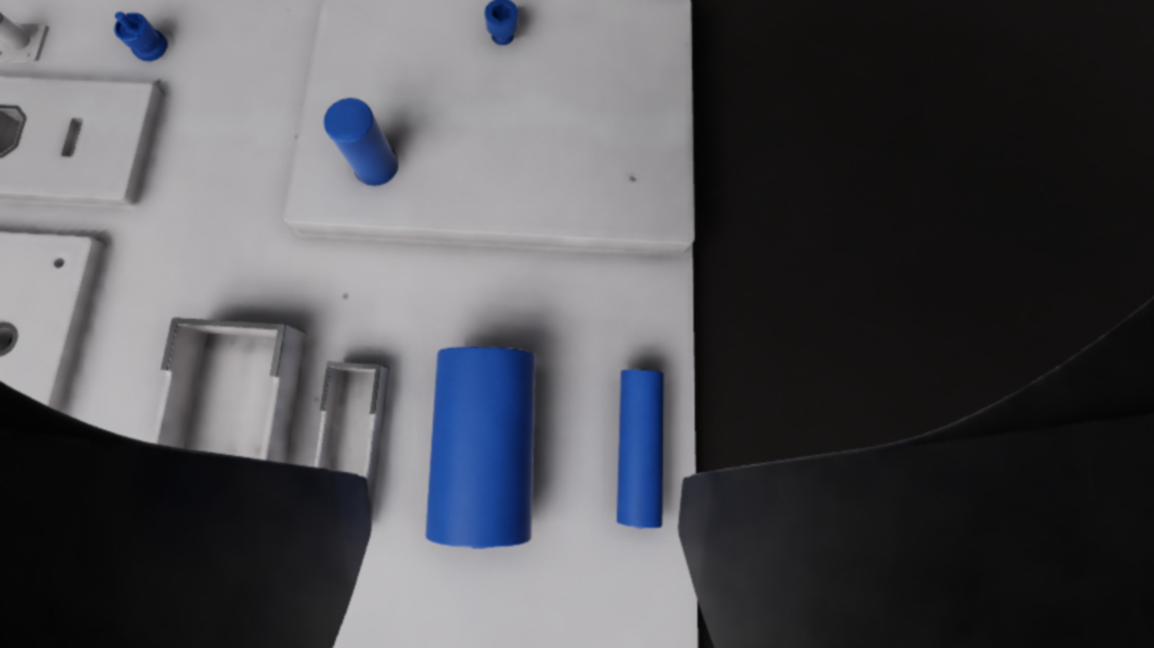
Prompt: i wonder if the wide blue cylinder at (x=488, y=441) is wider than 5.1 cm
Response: No.

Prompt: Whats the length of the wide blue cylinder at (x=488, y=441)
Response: 5.8 cm.

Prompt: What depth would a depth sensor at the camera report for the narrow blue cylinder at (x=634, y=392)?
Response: 21.2 cm.

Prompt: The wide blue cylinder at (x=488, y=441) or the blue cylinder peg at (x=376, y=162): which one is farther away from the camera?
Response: The blue cylinder peg.

